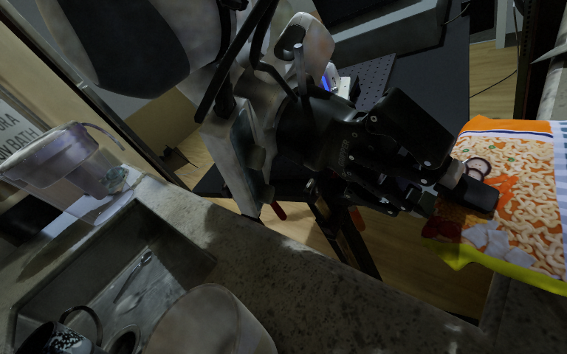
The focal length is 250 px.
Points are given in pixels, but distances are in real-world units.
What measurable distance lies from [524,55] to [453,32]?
0.223m

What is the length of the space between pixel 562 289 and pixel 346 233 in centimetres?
50.5

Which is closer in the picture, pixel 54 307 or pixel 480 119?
pixel 480 119

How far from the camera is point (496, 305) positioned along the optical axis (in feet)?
0.741

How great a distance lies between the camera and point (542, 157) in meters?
0.185

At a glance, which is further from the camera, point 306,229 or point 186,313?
point 306,229

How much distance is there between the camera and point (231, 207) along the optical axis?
2056mm

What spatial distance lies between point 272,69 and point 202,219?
428mm

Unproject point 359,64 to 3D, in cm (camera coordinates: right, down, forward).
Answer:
(22.1, -32.8, 73.4)

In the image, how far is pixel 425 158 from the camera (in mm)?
170

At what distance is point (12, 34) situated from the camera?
860mm

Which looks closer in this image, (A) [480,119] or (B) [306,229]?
(A) [480,119]

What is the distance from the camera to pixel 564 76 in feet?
1.233

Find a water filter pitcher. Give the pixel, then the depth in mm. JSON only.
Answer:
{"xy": [80, 186], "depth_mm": 690}

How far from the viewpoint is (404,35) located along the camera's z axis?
65.1cm

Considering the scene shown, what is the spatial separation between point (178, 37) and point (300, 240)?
141.1cm

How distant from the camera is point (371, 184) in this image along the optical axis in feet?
0.746

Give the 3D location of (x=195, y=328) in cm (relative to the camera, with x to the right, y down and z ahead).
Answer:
(-9.7, 16.7, 27.7)
